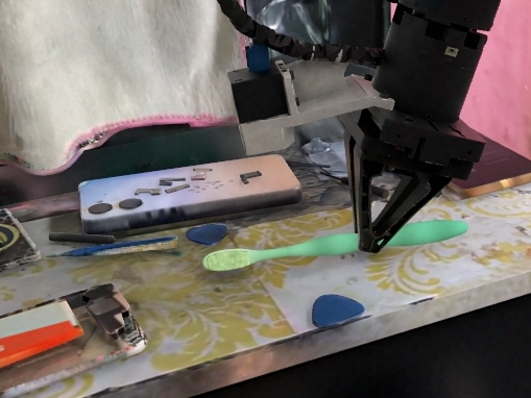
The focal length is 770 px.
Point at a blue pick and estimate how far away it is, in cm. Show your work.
Location: (332, 304)
Edges: (312, 311), (364, 311)
Apparent size = 364 - 312 = 52 px
Physical size ≈ 3.1 cm
Distance from the camera = focal length * physical size / apparent size = 770 * 3.1 / 52 = 45.9 cm
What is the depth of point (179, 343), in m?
0.44
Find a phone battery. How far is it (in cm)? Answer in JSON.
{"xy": [14, 336], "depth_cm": 42.9}
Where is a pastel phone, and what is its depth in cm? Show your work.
Location: (278, 180)
Edges: (80, 209), (297, 178)
Apparent size = sqrt((297 - 80)^2 + (209 - 178)^2) = 219 px
Physical size ≈ 16.4 cm
Distance from the camera = focal length * physical size / apparent size = 770 * 16.4 / 219 = 57.7 cm
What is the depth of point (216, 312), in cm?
46.5
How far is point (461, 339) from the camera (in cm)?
50.3
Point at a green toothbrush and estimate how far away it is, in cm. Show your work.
Location: (218, 260)
Edges: (202, 263), (357, 241)
Apparent size = sqrt((357 - 202)^2 + (263 - 241)^2) = 157 px
Physical size ≈ 10.2 cm
Distance from the camera = focal length * physical size / apparent size = 770 * 10.2 / 157 = 50.0 cm
